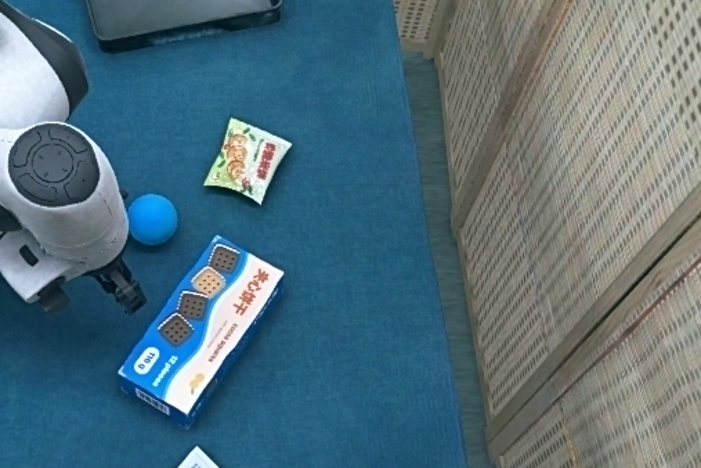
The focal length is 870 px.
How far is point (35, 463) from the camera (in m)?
0.988
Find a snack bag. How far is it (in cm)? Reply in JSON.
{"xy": [244, 154], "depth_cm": 115.4}
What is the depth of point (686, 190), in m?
1.001
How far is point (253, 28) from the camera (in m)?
1.299
